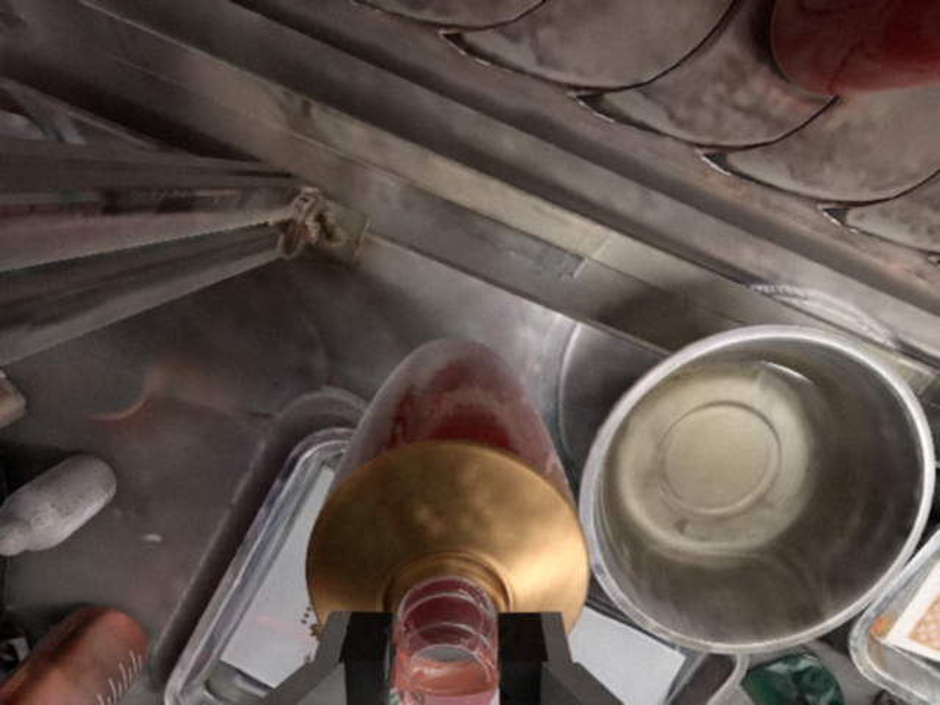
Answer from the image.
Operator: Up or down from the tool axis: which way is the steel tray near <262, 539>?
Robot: Go down.
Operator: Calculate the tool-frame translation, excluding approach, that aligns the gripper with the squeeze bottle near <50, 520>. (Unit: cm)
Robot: Move 22.6 cm to the left and 7.6 cm down.
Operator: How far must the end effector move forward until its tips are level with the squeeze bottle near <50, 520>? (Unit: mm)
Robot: Something like 174 mm.
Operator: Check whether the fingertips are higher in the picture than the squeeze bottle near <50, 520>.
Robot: No.
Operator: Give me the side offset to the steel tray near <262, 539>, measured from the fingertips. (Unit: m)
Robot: Just about 0.127 m to the left.
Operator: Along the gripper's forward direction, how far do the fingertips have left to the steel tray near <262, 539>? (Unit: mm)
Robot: Approx. 217 mm.
